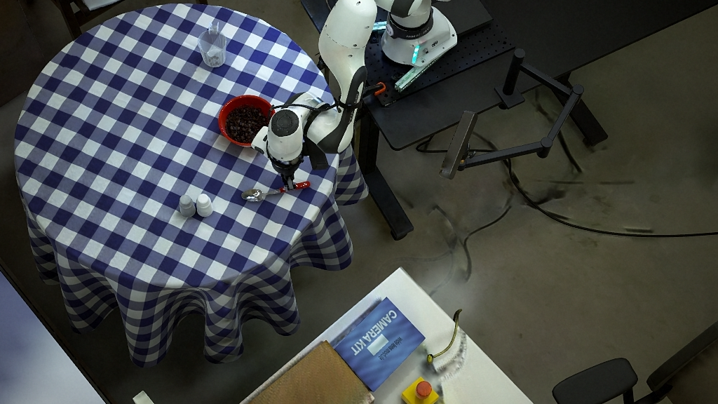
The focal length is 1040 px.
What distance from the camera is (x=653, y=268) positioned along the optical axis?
11.965ft

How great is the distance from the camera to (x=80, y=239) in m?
2.798

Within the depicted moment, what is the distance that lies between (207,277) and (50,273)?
69.9cm

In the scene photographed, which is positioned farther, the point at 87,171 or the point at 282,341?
the point at 282,341

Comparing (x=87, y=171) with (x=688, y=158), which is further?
(x=688, y=158)

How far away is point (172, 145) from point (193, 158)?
0.076 meters

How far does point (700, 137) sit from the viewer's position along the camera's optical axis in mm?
3885

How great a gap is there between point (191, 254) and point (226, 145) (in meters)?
0.342

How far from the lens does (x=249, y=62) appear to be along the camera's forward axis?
306.4cm

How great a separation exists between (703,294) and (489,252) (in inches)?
29.60

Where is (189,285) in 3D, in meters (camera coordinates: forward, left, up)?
(2.758, 0.448, -0.222)

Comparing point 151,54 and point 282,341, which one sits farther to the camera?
point 282,341

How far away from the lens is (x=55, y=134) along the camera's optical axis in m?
2.933

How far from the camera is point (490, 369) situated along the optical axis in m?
2.686

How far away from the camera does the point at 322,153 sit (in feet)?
8.875

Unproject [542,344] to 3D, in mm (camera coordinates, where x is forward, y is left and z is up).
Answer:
(3509, -617, -478)

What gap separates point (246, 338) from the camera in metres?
3.473

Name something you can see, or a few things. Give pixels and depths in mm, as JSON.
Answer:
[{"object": "blue carton", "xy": [376, 340], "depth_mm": 2641}, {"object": "emergency stop button", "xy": [416, 393], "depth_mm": 2580}, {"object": "spoon", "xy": [252, 197], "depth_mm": 2866}, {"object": "clear jug", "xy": [216, 38], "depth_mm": 3037}, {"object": "red bowl", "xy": [257, 100], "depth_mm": 2954}]
